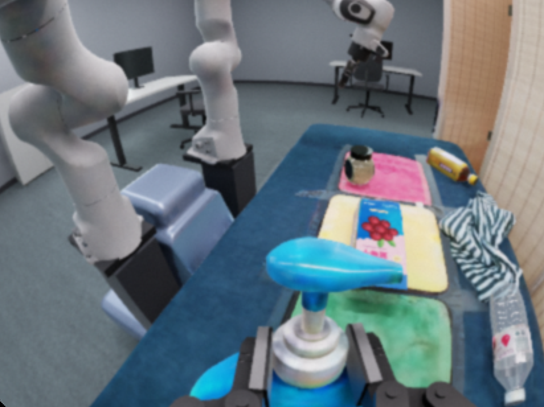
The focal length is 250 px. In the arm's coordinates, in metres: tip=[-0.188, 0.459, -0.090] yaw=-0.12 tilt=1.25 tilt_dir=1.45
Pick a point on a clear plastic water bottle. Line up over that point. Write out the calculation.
Clear plastic water bottle: at (508, 334)
Going straight down, the gripper lands at: (309, 352)
Gap right in the picture ~ 0.331 m
Gap up in the picture ~ 0.025 m
Picture right, in the arm's axes = (cos(yaw), sin(yaw)) = (cos(-0.12), sin(-0.12)) = (0.993, -0.120)
Picture up, in the arm's axes = (-sin(yaw), cos(yaw)) = (0.120, 0.993)
Move = gap right * picture right + gap up * picture up = 0.331 * (0.993, -0.120) + 0.025 * (0.120, 0.993) = (0.332, -0.015) m
Target = tip + move = (-0.188, 0.459) + (0.332, -0.015) = (0.144, 0.444) m
Length of the move = sqrt(0.332**2 + (-0.015)**2) = 0.332 m
Lined up before the move (within 0.02 m)? 0.332 >= 0.02, so no
